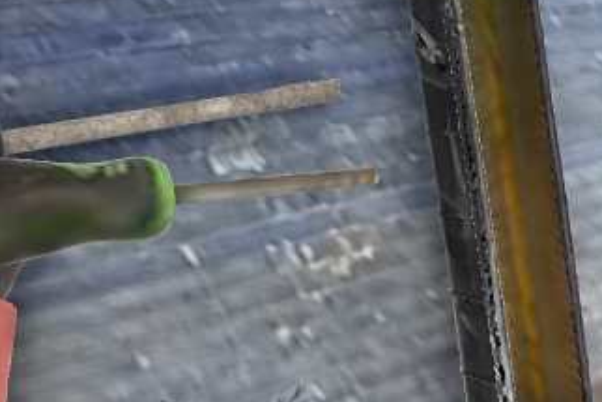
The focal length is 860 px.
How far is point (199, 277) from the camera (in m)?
0.302
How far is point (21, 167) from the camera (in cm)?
20.3
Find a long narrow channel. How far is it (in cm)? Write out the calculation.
Location: (487, 30)
Endpoints: (417, 60), (543, 46)
Size in pixels = √((543 - 417)² + (60 - 46)²) = 127 px
True size ≈ 4.7 cm
Distance = focal length · true size / size in pixels = 860 · 4.7 / 127 = 31.8 cm
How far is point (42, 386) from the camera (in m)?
0.275
